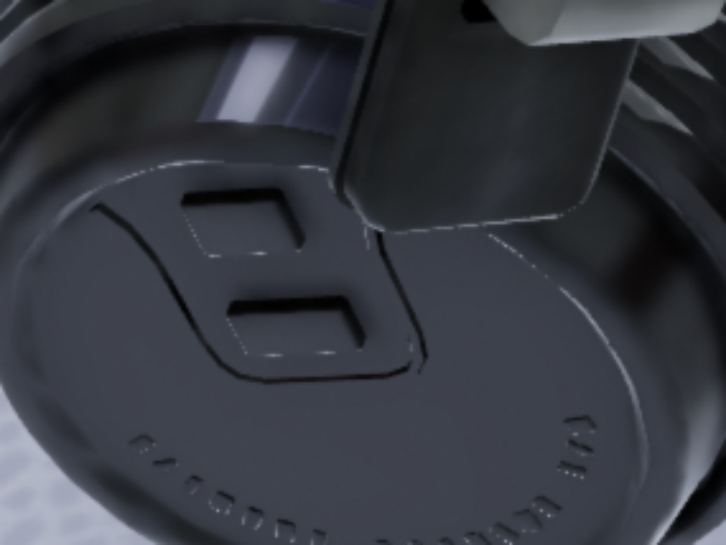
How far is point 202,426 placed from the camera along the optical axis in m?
0.713

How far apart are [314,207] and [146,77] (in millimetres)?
19

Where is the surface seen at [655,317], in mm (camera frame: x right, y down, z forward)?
(26, 4, 686)

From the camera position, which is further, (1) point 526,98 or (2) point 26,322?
(2) point 26,322

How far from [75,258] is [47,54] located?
0.064ft

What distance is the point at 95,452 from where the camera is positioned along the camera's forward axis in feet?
2.364

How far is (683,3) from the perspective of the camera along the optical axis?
23.80 inches

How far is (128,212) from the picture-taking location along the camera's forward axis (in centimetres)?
69.3

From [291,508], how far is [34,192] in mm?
45

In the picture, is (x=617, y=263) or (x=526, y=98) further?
(x=617, y=263)

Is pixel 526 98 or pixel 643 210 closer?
pixel 526 98

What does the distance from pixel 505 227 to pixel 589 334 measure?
1.6 centimetres

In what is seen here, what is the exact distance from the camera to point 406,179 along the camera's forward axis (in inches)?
24.55

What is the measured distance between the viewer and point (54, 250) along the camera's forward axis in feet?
2.297

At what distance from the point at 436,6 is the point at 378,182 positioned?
0.018m

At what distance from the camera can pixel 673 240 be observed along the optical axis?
2.257 ft

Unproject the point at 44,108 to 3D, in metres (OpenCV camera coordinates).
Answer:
(-0.029, -0.015, 0.697)

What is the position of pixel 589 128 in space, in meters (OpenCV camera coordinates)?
(0.018, -0.012, 0.628)

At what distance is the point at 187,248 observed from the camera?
2.279 ft

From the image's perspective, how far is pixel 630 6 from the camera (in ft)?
1.976
